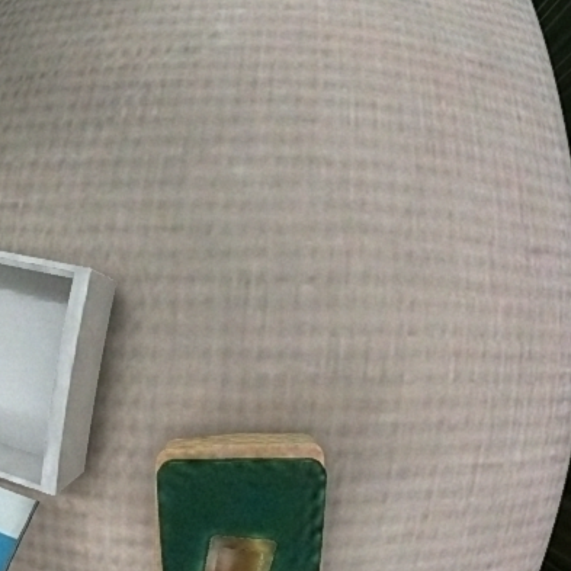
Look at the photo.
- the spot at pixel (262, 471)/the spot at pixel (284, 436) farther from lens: the spot at pixel (284, 436)
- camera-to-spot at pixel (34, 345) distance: 17.1 centimeters
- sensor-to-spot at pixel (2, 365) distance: 16.8 centimeters
